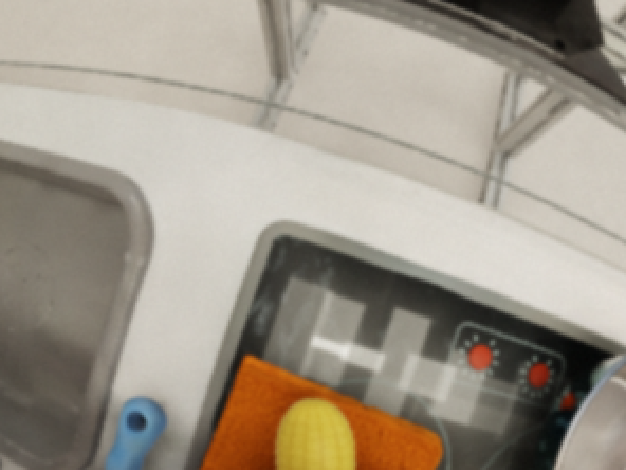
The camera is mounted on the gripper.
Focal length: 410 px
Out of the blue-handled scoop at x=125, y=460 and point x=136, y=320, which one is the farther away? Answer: Point x=136, y=320 is the farther one.
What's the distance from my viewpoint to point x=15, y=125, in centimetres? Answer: Its depth is about 21.6 centimetres.
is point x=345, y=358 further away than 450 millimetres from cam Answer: no
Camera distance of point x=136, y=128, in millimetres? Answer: Maybe 211 millimetres.
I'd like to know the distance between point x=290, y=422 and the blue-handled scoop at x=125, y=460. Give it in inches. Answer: Estimated: 3.5 inches.
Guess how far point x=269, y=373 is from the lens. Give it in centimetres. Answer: The camera is 17.5 centimetres from point x=269, y=373.
